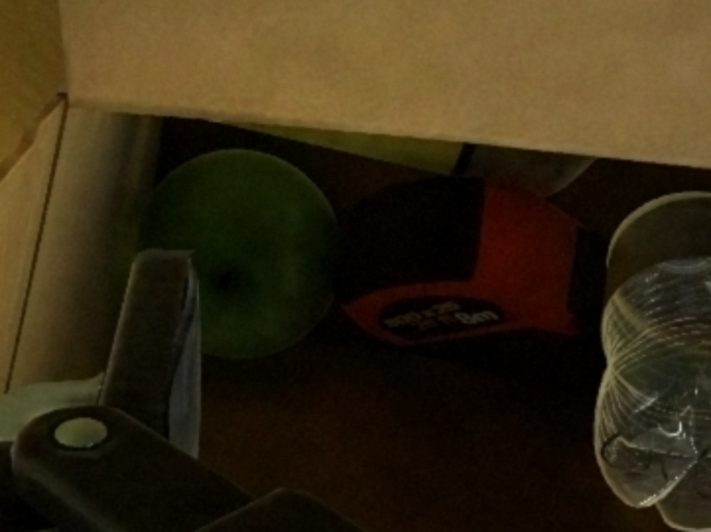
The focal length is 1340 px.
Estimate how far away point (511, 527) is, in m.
0.432
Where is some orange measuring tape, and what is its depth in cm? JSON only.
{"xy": [448, 300], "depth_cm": 44.8}
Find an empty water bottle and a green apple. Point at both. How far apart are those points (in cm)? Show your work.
Empty water bottle: at (690, 420), depth: about 37.8 cm
Green apple: at (233, 227), depth: about 45.2 cm
Offset across the image: about 14.6 cm
Depth offset = 45.2 - 37.8 = 7.4 cm
Total distance = sqrt(offset across the image^2 + depth offset^2) = sqrt(14.6^2 + 7.4^2) = 16.4 cm
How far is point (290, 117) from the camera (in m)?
0.269
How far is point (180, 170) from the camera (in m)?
0.472
